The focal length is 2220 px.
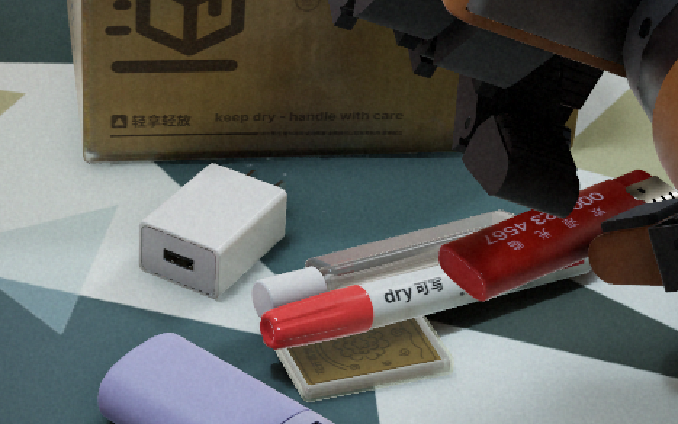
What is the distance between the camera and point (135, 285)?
80.7 cm

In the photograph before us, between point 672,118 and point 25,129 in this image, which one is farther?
point 25,129

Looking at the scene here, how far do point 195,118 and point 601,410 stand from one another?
206 millimetres

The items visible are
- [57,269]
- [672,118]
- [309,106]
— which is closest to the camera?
[672,118]

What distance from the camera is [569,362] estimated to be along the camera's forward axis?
2.573 ft

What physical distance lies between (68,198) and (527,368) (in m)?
0.193

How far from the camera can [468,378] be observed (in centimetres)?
77.3

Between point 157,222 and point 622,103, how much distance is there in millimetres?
232

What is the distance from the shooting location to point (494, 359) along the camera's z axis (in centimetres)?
78.3

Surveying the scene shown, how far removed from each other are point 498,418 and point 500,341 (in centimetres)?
4.3

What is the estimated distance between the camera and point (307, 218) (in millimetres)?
849

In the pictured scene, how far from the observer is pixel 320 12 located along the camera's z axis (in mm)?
844

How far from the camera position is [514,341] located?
0.792m

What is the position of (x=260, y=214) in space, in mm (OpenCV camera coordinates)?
(-29, 1, 810)

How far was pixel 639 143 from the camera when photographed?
908 mm

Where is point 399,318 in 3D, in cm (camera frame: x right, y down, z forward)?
(2.1, 3.7, 77.9)

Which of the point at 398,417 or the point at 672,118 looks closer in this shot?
the point at 672,118
